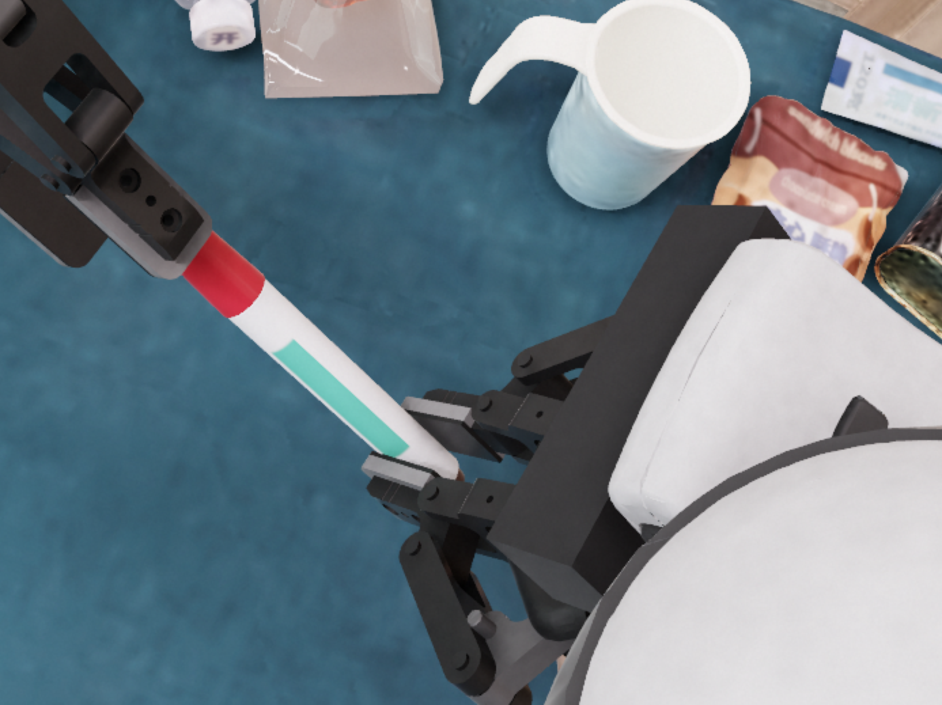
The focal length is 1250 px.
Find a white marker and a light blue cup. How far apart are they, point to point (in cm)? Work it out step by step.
White marker: pixel (309, 351), depth: about 38.8 cm
Light blue cup: pixel (666, 76), depth: about 64.2 cm
Difference in the image plane: about 20.1 cm
Depth difference = 64.2 - 38.8 = 25.4 cm
Straight-line distance = sqrt(difference in the image plane^2 + depth difference^2) = sqrt(20.1^2 + 25.4^2) = 32.4 cm
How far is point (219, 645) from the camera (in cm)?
56.7
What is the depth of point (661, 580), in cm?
13.9
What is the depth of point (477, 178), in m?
0.67
